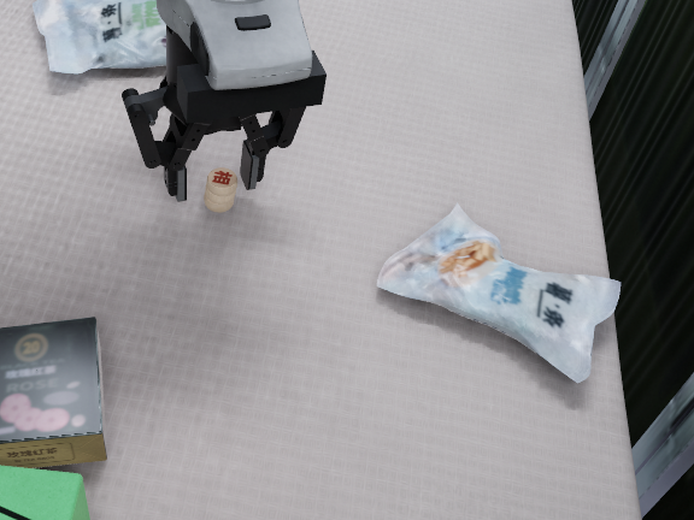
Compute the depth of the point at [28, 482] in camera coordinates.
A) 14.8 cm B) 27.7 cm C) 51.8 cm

C

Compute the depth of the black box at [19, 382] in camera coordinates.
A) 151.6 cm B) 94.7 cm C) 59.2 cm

C

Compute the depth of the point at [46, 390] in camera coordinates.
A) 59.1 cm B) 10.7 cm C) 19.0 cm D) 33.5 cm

A

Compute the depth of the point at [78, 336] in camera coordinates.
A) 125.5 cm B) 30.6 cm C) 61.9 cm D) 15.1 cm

C

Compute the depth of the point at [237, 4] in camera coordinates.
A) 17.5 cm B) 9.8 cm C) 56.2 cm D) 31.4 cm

C

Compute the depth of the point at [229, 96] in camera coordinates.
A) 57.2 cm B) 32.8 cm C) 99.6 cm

A

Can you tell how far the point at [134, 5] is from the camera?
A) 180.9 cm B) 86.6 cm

B

